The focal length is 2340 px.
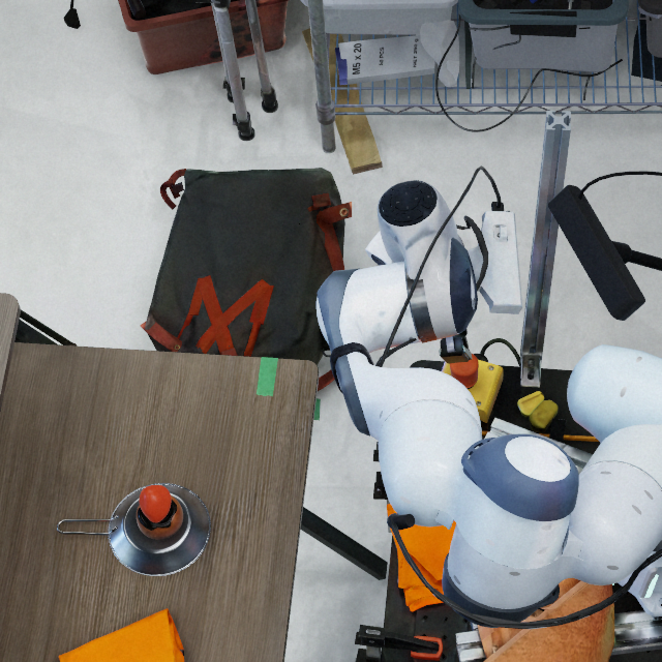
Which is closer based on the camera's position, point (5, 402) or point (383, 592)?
point (5, 402)

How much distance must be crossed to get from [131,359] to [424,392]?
847mm

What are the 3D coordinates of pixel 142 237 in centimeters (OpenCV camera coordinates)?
(-33.8, -16.7, 418.8)

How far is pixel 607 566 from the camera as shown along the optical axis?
2.394 m

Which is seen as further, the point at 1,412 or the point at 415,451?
the point at 1,412

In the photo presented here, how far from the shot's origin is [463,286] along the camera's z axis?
8.752 feet

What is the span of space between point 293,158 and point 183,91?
26.1cm

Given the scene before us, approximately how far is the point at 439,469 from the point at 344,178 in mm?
1879

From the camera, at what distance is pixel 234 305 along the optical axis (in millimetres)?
3922

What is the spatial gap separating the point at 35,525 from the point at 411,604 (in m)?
0.525

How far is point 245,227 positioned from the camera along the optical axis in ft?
13.106

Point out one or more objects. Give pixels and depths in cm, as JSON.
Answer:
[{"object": "clamp", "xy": [372, 642], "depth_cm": 291.3}, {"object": "steel frying pan", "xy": [175, 546], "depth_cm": 305.8}]

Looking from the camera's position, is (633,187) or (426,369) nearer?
(426,369)

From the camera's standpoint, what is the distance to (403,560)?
2993 mm

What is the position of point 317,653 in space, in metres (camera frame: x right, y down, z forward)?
(-0.022, 0.517, 3.754)

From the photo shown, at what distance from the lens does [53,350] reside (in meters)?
3.250

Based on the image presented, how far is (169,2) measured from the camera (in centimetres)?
419.2

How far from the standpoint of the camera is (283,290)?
12.874 ft
